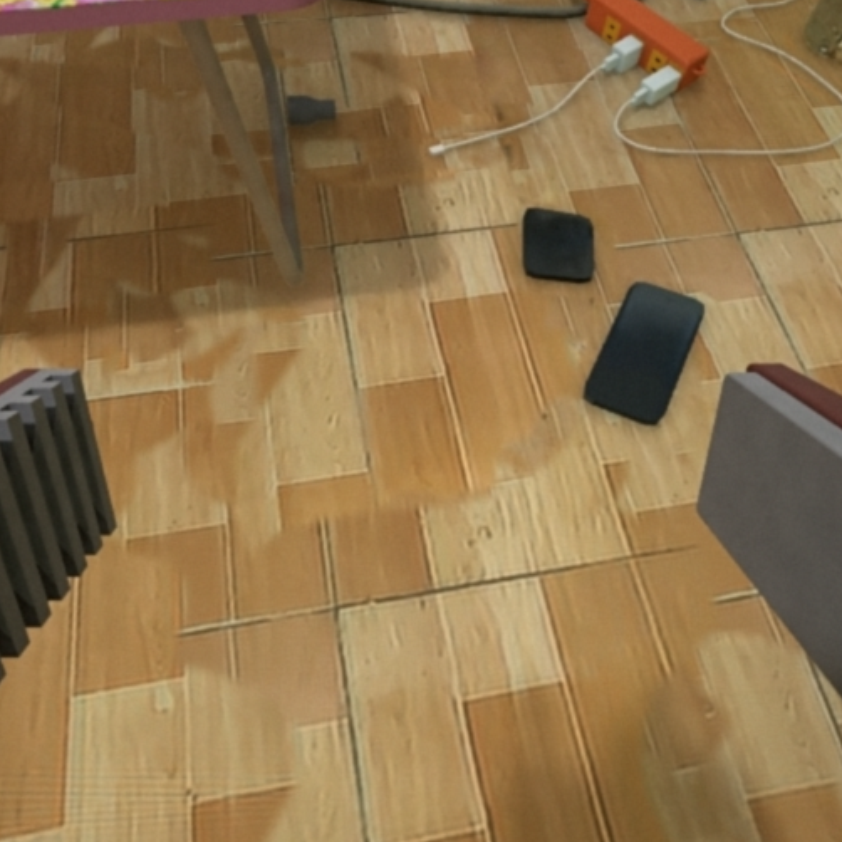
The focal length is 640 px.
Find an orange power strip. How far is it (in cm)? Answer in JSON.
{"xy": [683, 54], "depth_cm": 78.4}
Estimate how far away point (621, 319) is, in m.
0.66
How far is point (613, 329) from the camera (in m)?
0.65
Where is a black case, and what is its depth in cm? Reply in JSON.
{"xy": [552, 233], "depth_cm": 70.4}
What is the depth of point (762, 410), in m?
0.06
